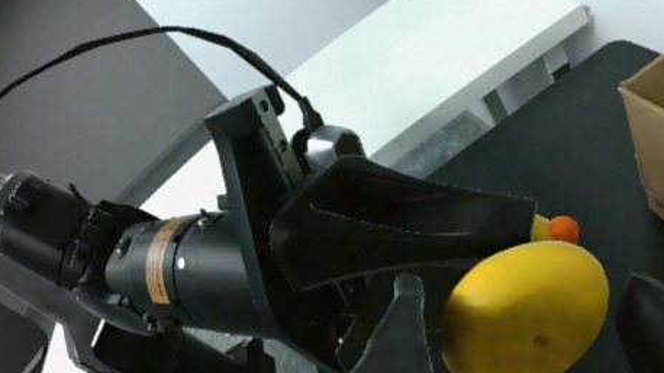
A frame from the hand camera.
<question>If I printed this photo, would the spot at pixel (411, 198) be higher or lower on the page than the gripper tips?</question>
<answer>The spot at pixel (411, 198) is higher in the photo.</answer>
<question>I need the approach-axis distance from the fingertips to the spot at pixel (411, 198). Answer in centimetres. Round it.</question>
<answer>4 cm.</answer>
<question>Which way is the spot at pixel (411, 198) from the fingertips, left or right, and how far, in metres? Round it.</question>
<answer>My estimate is 0.03 m left.</answer>
